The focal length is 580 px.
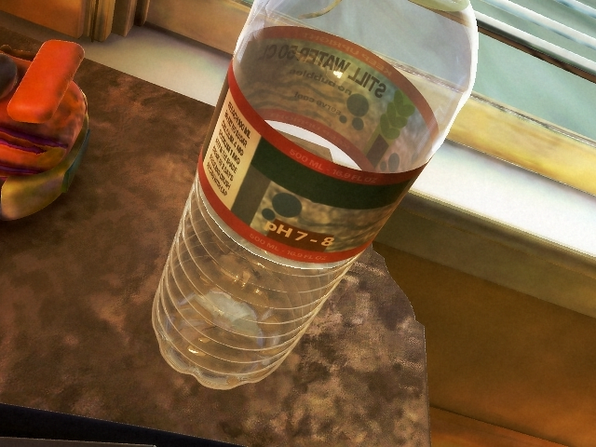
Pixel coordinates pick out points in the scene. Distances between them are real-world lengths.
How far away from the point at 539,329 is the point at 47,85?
59.2 cm

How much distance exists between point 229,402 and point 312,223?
0.112m

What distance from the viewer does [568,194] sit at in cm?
53.7

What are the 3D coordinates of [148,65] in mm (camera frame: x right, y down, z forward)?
(-114, -120, 442)

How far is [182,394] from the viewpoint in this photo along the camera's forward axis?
23.3 cm

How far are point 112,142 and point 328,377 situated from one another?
167mm

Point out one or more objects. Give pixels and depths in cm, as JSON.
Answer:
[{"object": "clear plastic bottle", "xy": [292, 117], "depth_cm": 13.9}]

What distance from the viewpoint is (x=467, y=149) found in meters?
0.526

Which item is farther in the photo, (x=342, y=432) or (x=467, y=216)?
(x=467, y=216)

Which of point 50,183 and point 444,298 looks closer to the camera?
point 50,183

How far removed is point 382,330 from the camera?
0.293 m

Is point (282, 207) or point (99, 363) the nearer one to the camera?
point (282, 207)

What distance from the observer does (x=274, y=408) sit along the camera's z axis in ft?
0.797

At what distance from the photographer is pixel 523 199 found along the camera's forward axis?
0.504 m

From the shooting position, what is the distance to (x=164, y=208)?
0.293 metres

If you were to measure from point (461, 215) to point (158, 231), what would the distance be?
275 millimetres

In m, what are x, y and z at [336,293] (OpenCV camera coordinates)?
(0.020, 0.036, 0.298)

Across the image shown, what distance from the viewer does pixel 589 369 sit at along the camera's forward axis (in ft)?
2.291
